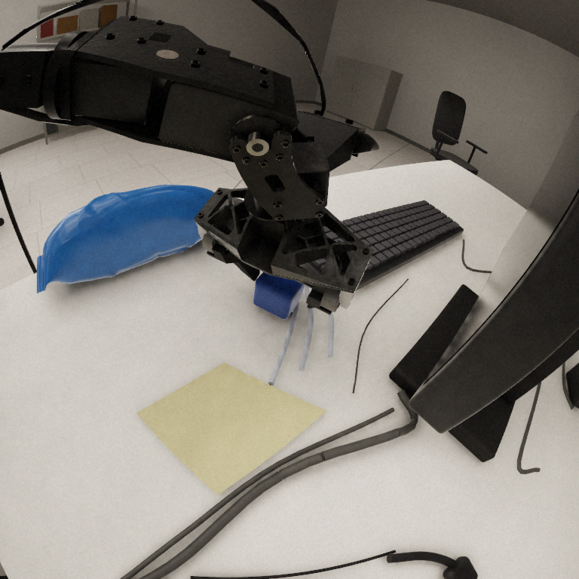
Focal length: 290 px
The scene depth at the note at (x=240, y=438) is 23 cm.
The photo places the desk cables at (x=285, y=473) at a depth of 21 cm.
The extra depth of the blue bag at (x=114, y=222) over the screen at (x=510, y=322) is 15 cm.
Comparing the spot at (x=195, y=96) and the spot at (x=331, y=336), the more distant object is the spot at (x=331, y=336).
